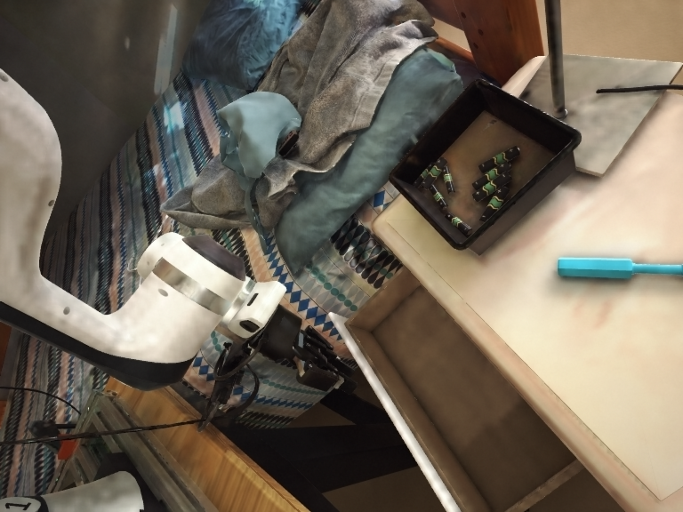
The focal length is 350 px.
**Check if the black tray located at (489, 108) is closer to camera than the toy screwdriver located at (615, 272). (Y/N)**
N

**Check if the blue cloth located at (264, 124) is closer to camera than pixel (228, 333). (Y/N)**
N

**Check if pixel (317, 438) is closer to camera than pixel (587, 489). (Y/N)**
Y

